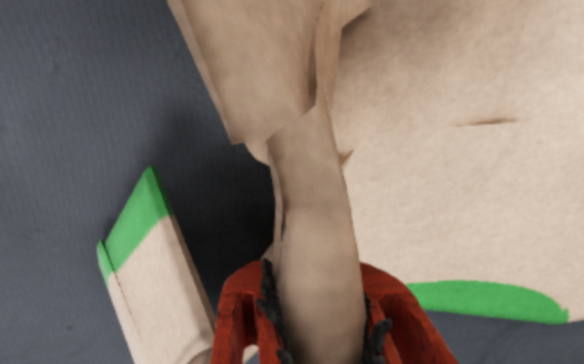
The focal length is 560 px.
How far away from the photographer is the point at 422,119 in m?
0.192

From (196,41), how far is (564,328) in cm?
30.6

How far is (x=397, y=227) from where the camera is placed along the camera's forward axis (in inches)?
9.31

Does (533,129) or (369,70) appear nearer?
(369,70)

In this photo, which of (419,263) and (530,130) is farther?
(419,263)

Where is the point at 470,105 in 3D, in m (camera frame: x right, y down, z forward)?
(0.063, -0.027, 0.198)

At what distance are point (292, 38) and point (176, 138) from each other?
115mm

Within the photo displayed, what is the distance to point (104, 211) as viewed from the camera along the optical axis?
22.9cm

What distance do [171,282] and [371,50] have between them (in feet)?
0.292

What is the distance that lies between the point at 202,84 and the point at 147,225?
0.179 feet

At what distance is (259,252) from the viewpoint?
10.04 inches

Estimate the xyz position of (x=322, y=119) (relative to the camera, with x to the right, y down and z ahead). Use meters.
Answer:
(0.005, -0.010, 0.090)

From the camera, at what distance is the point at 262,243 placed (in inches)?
9.89

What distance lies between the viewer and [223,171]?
221 mm

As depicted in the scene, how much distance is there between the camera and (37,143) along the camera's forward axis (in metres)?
0.203

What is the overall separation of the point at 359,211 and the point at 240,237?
57 millimetres

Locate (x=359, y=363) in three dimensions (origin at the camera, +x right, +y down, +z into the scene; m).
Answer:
(0.010, 0.027, 0.086)

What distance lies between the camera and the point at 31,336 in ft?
0.924

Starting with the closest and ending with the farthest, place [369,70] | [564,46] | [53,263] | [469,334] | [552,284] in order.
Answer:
[369,70]
[564,46]
[53,263]
[552,284]
[469,334]

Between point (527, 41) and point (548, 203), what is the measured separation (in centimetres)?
8.5

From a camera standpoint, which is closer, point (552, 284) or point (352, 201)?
point (352, 201)

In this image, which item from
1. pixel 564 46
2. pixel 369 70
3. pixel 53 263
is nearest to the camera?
pixel 369 70

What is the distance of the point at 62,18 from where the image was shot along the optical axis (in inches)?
6.73
